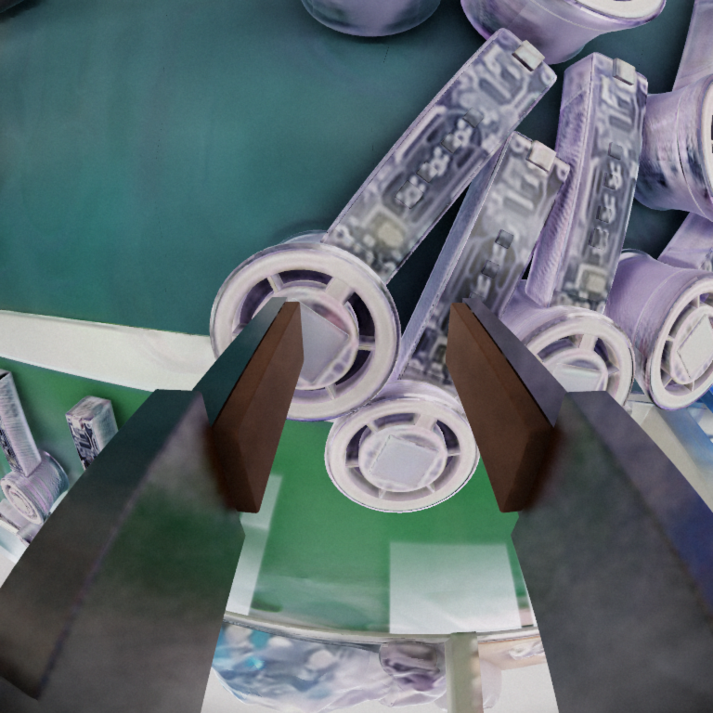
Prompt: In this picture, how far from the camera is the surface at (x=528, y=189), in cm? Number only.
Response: 10.3

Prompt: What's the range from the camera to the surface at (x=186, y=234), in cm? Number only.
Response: 14.8

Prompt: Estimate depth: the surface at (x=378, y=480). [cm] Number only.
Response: 13.7

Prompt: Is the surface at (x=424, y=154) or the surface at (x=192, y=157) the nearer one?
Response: surface at (x=424, y=154)

